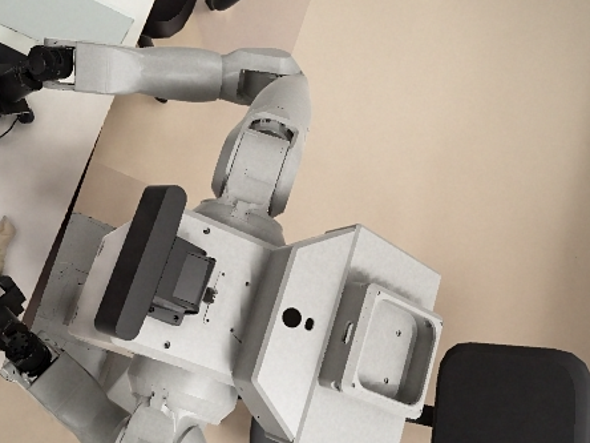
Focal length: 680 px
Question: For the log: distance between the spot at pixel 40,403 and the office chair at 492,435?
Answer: Approximately 1.14 metres.

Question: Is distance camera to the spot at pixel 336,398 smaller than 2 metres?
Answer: Yep

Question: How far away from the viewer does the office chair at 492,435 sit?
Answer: 1.77 metres.

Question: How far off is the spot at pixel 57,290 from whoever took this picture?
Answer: Around 1.89 metres.

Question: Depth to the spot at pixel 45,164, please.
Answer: It's 1.42 metres away.

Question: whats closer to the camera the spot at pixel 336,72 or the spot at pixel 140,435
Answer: The closer one is the spot at pixel 140,435.

